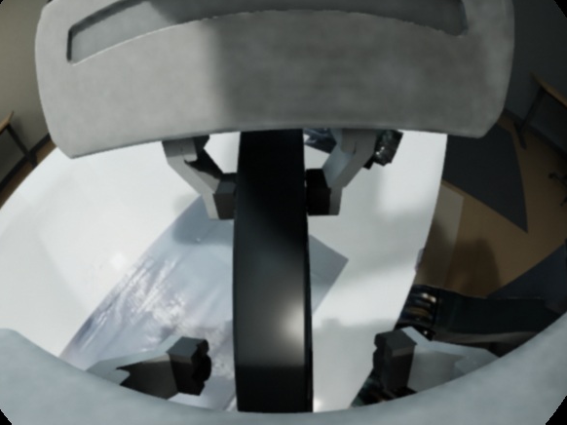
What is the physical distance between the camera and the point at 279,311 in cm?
7.5

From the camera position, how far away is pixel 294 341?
0.232 feet

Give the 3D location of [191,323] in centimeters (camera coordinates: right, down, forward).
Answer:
(-8.3, 10.2, 19.0)

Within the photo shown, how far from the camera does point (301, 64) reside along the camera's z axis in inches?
2.35

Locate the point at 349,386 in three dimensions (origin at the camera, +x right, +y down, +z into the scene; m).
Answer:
(0.055, 0.143, 0.154)

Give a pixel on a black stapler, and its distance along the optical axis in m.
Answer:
[283,304], 0.076 m

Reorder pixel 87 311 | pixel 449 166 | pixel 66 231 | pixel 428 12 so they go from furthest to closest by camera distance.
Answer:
pixel 449 166, pixel 66 231, pixel 87 311, pixel 428 12

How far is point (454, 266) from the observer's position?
0.938 metres

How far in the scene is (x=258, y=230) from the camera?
0.289ft

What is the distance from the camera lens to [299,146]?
0.105 meters

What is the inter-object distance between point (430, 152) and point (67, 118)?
0.407 m

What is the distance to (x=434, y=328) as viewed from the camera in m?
0.341

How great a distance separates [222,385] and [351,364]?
109 millimetres

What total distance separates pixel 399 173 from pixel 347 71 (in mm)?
265

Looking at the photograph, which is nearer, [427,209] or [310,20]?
[310,20]

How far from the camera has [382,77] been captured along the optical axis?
61 millimetres

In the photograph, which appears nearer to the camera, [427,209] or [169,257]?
[169,257]

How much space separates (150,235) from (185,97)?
22.9 cm
